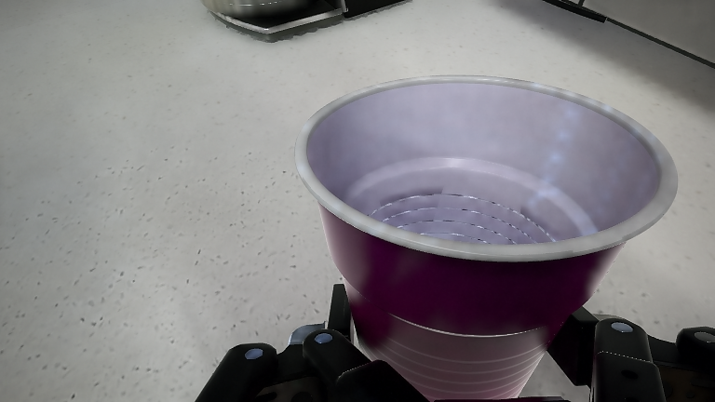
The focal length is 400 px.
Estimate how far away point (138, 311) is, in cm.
22.9
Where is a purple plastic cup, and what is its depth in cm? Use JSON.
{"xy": [497, 240], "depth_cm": 16.1}
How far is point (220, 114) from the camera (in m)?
0.344
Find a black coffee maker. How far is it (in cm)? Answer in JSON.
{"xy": [318, 16], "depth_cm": 42.1}
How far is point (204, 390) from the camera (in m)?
0.093
